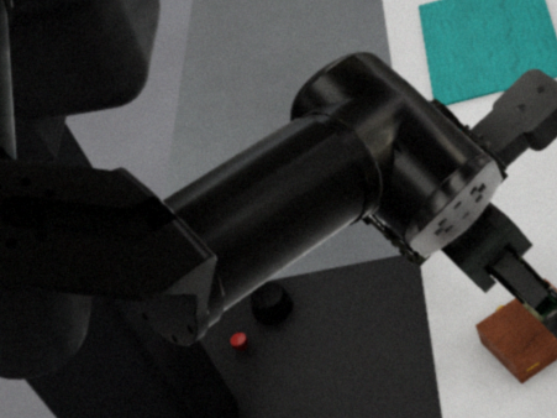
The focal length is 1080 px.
Is the cover near (483, 36) nearer to the camera than the spot at (269, 319), or the other way round?
Options: the spot at (269, 319) | the cover near (483, 36)

the cover near (483, 36)

Relative to the camera, is the spot at (47, 213) nearer than the spot at (495, 199)?
Options: Yes | No

Yes

From where this photo was taken, how far away is the spot at (38, 230)?
Options: 114 cm | 237 cm | 55 cm | 26 cm

55 cm

Who's farther from the camera here, the spot at (235, 293) or the spot at (230, 312)?
Options: the spot at (230, 312) | the spot at (235, 293)

the spot at (230, 312)

Give me the depth of the spot at (110, 57).
Options: 895 cm | 209 cm | 101 cm | 433 cm

101 cm

